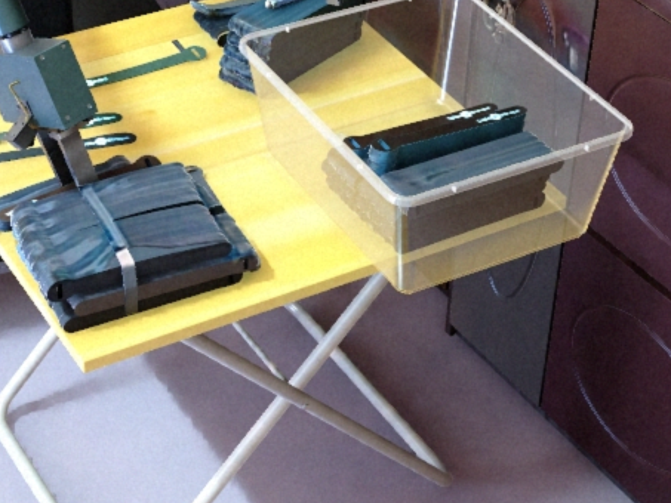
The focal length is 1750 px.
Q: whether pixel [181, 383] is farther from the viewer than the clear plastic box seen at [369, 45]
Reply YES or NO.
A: YES
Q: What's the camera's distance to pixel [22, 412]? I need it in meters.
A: 2.42 metres
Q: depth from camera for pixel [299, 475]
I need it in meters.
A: 2.34 metres
